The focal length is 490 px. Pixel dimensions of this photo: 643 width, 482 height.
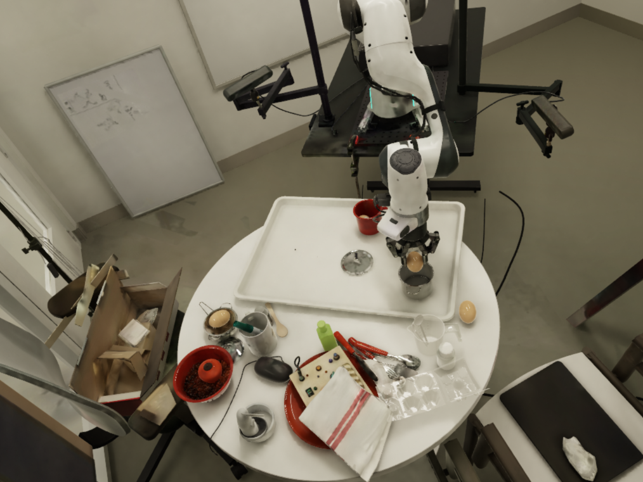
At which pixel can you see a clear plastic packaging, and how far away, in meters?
(443, 379), 1.182 meters

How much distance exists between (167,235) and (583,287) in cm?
220.2

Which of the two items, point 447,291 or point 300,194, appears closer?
point 447,291

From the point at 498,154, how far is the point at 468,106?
3.854ft

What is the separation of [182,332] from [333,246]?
0.530 metres

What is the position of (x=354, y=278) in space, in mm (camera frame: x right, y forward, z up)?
(97, 1465, -112)

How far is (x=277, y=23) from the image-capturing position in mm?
2761

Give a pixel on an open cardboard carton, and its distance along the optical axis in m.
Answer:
[144,305], 1.866 m

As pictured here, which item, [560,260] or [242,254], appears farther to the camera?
[560,260]

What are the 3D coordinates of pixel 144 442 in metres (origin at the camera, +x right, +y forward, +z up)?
(-0.732, 2.039, -0.836)

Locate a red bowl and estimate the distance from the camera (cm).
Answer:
[186,361], 132.7 cm

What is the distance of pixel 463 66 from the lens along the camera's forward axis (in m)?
1.719

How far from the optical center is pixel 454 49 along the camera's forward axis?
2.041m

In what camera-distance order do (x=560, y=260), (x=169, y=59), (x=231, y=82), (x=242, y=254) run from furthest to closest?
(x=231, y=82) → (x=169, y=59) → (x=560, y=260) → (x=242, y=254)

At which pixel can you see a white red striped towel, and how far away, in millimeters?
(357, 409), 1119 millimeters

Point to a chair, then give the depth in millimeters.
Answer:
[495,432], 1207 millimeters

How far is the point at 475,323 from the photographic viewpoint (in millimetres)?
1287

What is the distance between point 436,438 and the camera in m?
1.110

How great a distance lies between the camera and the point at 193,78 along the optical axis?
2766 mm

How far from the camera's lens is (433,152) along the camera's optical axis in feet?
3.676

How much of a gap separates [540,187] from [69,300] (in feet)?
7.409

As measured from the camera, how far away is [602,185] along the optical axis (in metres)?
2.500
